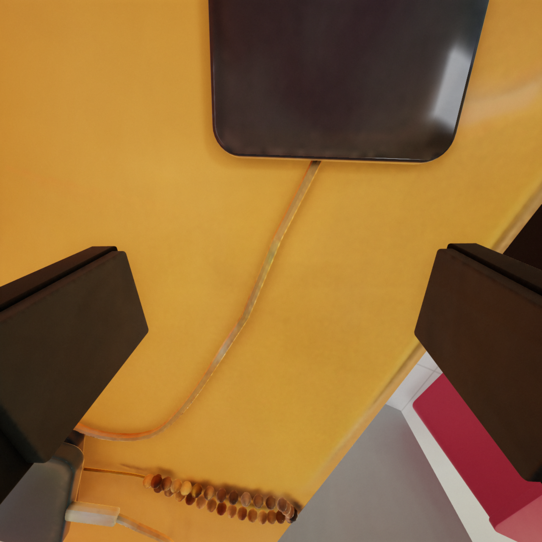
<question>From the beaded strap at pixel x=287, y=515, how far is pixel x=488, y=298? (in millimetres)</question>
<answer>178 millimetres</answer>
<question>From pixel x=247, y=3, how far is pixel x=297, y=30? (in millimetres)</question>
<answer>16 millimetres</answer>
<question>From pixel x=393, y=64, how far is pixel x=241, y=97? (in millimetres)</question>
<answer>46 millimetres</answer>
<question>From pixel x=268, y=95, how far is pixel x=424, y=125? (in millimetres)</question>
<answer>50 millimetres</answer>
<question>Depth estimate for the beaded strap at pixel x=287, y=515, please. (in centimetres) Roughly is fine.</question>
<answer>15 centimetres</answer>
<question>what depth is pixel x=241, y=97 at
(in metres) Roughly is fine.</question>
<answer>0.08 metres</answer>
